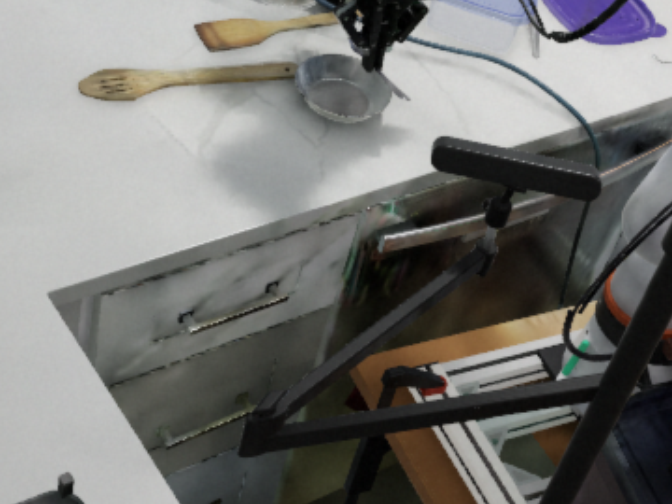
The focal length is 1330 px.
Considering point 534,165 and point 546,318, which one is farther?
point 546,318

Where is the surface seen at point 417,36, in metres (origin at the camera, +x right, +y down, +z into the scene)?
(0.119, -0.315, 1.945)

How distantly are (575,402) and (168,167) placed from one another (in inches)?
24.42

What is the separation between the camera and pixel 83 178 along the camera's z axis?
1.603m

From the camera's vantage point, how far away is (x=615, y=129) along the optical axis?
1.972 metres

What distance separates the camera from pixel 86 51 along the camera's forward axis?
1.769 m

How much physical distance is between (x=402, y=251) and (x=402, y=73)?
0.819ft

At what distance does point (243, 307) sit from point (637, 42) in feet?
2.532

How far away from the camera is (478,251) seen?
1419 mm

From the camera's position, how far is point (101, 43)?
1786mm

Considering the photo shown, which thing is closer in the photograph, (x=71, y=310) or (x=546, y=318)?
(x=71, y=310)

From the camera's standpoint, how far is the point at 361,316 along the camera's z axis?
193.2cm

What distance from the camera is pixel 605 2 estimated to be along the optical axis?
2110 millimetres

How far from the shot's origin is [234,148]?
66.72 inches

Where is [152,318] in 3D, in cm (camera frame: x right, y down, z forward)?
(-22.6, 8.2, 163.9)

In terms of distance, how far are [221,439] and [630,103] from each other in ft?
2.543

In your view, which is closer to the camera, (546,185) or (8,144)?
(546,185)
